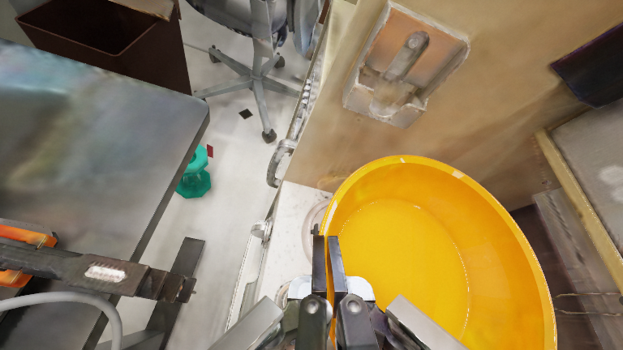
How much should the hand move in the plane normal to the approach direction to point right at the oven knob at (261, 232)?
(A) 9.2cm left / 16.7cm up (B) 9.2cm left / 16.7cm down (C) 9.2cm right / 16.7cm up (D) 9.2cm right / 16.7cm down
B
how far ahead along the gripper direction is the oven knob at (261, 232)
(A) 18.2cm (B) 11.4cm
A
